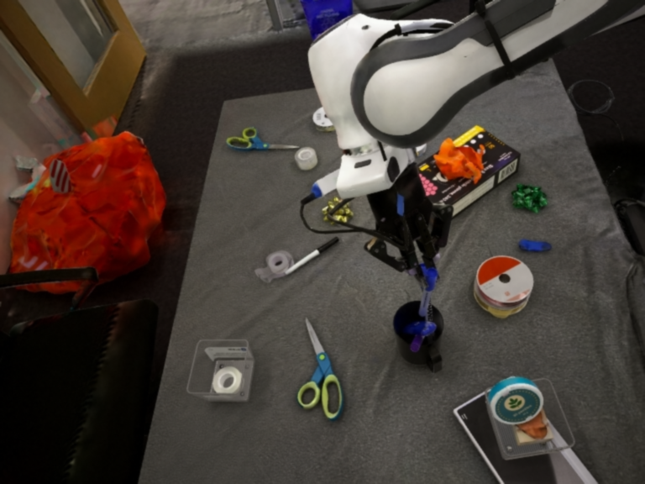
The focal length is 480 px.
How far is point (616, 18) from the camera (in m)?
0.361
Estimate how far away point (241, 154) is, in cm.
126.8
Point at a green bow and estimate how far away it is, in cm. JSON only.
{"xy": [534, 201], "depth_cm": 100.9}
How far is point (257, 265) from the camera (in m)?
1.051
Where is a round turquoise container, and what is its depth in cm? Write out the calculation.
Pixel: (527, 403)
Opposite edges: (491, 408), (540, 392)
Span in pixels = √((540 − 491)² + (408 − 392)²) = 52 px
Physical span ≈ 7.5 cm
Depth = focal length × physical span / span in pixels = 480 × 7.5 / 52 = 69.2 cm
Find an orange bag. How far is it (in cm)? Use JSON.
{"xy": [58, 229], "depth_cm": 179.1}
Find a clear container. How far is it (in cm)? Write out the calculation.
Pixel: (233, 352)
Opposite edges: (190, 370), (253, 370)
Span in pixels = 253 − 190 = 63 px
Physical span ≈ 11.3 cm
Depth = focal length × physical span / span in pixels = 480 × 11.3 / 63 = 86.1 cm
